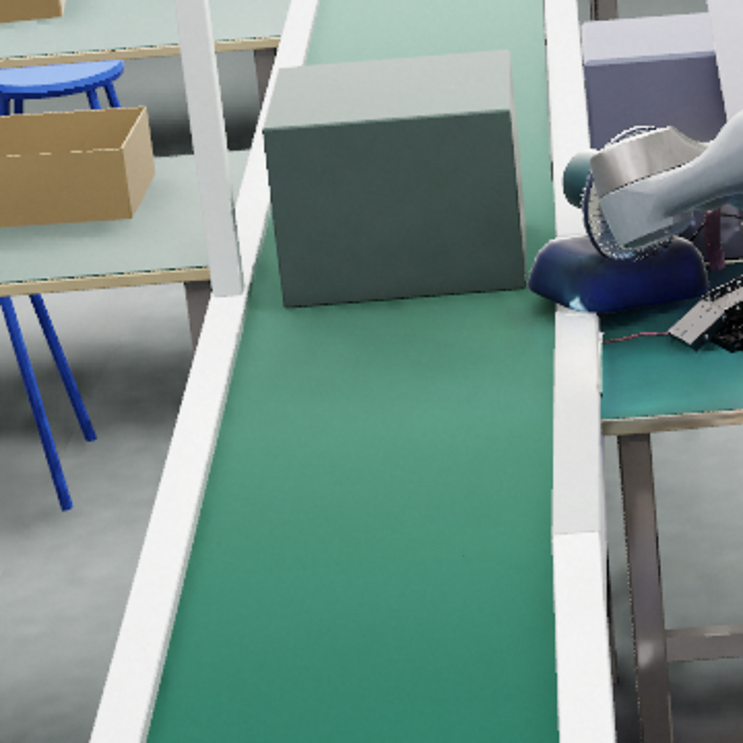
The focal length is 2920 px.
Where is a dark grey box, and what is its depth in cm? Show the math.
Position in the image: (358, 201)
Edge pixels: (268, 189), (519, 169)
Size in the image = sqrt((519 - 268)^2 + (189 - 169)^2) = 252 px
True size ≈ 33.5 cm
Distance from the camera = focal length * true size / size in the image = 2920 * 33.5 / 252 = 388.2 cm
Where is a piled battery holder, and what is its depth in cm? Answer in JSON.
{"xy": [727, 335], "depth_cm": 375.2}
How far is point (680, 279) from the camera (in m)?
3.866
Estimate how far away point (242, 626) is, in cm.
306.0
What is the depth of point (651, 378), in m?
3.637
